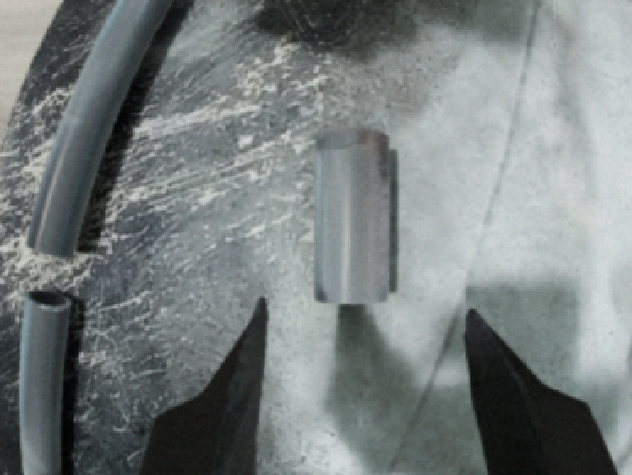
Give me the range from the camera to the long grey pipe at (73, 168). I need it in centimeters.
12.0
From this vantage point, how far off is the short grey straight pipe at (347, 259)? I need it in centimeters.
11.2
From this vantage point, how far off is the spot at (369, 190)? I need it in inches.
4.4
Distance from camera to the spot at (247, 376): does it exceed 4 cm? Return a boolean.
true
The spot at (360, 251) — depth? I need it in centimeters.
11.2
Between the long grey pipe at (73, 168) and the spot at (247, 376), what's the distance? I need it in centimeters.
11.0
